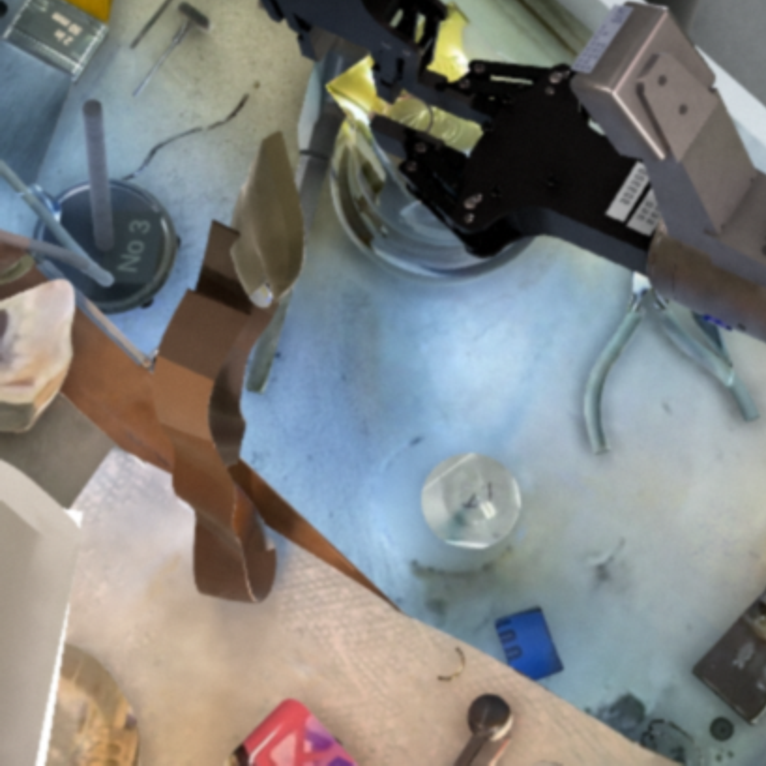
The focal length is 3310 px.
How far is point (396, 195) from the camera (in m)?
1.625
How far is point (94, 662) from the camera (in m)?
1.330
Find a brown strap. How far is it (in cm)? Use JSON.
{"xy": [190, 347], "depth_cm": 105.0}
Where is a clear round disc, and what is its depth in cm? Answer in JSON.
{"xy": [480, 502], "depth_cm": 165.8}
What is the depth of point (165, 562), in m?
1.354
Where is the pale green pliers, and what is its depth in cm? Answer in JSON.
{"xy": [602, 371], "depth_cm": 168.6}
